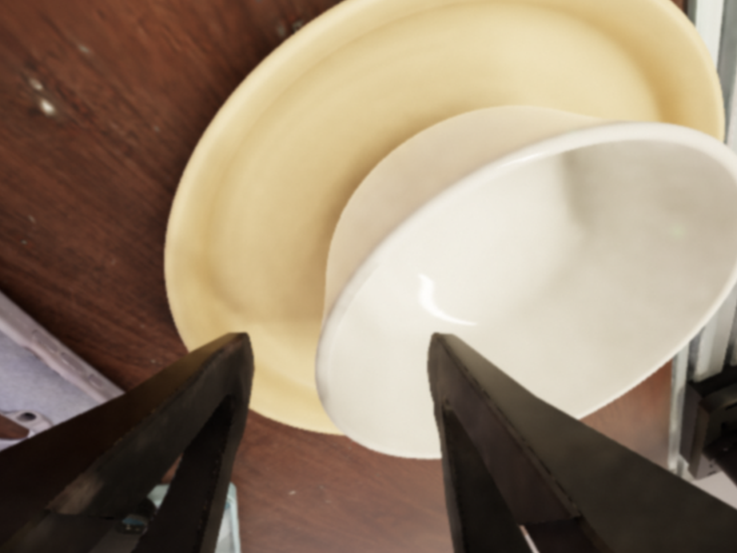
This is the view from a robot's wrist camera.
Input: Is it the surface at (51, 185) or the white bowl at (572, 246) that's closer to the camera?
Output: the surface at (51, 185)
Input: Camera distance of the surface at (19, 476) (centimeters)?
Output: 4.3 centimeters
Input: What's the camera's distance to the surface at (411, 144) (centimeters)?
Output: 9.9 centimeters
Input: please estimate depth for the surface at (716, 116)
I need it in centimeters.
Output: 12.1 centimeters
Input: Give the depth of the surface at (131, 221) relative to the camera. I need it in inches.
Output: 5.3 inches
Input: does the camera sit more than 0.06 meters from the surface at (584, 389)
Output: yep
